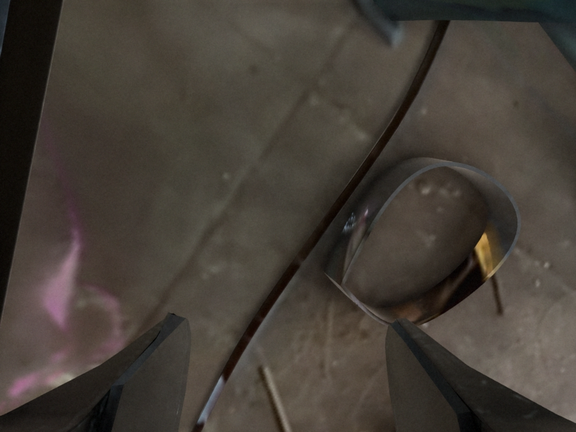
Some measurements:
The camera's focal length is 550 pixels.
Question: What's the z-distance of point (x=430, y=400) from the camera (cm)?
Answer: 10.1

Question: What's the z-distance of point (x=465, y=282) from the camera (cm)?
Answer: 39.0

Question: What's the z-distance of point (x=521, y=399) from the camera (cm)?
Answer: 8.9

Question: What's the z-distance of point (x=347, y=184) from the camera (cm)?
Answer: 36.7

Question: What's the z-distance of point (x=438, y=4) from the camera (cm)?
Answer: 29.1

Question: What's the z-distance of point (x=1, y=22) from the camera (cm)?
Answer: 15.2

